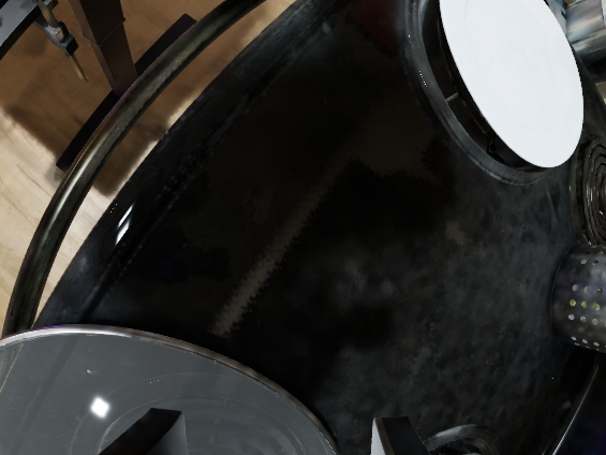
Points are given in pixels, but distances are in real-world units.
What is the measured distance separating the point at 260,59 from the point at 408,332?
0.215 metres

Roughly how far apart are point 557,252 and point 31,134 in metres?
1.323

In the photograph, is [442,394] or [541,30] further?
[541,30]

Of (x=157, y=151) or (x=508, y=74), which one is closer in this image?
(x=157, y=151)

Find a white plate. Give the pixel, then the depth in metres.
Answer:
(533,48), 0.279 metres

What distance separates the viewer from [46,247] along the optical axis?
22.0cm

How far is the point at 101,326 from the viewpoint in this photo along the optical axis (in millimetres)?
162

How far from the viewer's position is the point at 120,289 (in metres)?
0.185

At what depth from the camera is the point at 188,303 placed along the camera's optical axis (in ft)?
0.649

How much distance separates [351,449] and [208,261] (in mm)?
180

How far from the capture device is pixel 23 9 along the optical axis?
0.813 ft

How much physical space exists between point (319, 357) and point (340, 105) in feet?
0.557

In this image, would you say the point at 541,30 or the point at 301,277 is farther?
the point at 541,30

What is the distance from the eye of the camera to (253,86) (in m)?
0.201

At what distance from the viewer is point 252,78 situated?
0.199 meters

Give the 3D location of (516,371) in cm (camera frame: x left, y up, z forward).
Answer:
(-21.7, -15.1, 29.7)

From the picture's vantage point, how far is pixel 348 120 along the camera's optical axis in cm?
23.0

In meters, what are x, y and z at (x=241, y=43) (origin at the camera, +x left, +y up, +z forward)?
(0.217, 0.637, 1.103)
